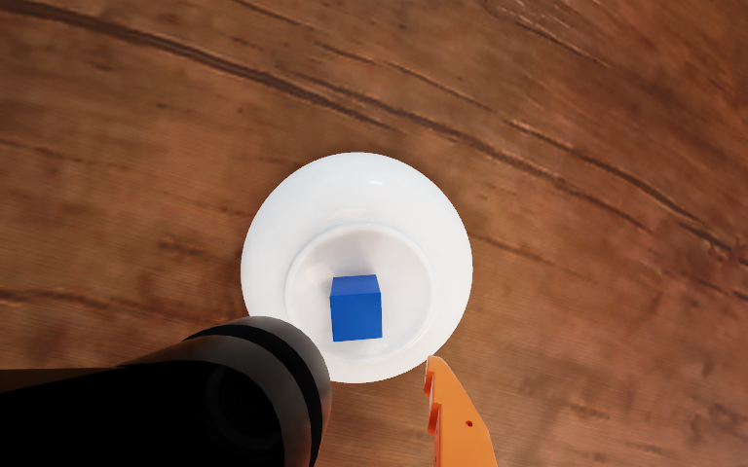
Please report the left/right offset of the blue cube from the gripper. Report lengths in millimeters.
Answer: 7 millimetres to the left
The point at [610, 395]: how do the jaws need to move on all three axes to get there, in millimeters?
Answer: 198 millimetres to the right / 135 millimetres down / 75 millimetres forward
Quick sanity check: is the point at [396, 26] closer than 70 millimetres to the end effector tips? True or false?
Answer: False
